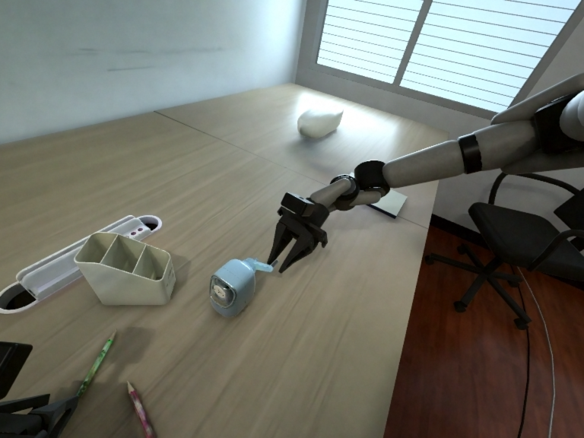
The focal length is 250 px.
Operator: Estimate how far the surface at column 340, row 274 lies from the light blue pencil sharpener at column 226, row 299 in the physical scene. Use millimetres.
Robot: approximately 269 mm
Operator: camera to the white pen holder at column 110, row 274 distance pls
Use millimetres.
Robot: approximately 379 mm
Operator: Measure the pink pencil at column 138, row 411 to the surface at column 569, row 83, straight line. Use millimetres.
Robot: approximately 700 mm
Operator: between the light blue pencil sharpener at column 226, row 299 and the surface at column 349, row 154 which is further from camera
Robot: the surface at column 349, row 154
